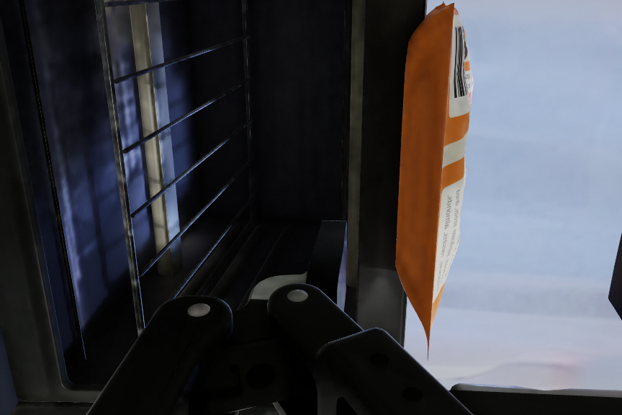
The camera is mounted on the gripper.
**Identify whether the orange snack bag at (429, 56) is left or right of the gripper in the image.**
left

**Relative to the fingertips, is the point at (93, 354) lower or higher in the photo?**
Lower

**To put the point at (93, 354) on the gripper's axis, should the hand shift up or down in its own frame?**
down

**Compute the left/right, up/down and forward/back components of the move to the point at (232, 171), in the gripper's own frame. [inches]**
left: 5.6; down: 2.9; forward: 10.7

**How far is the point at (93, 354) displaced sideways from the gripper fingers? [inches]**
left: 6.8

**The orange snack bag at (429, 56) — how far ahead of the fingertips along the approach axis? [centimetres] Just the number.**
3.8

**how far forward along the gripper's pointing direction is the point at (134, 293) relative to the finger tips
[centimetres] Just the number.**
7.4

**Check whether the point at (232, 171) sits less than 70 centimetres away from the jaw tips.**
Yep

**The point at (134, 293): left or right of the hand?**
left

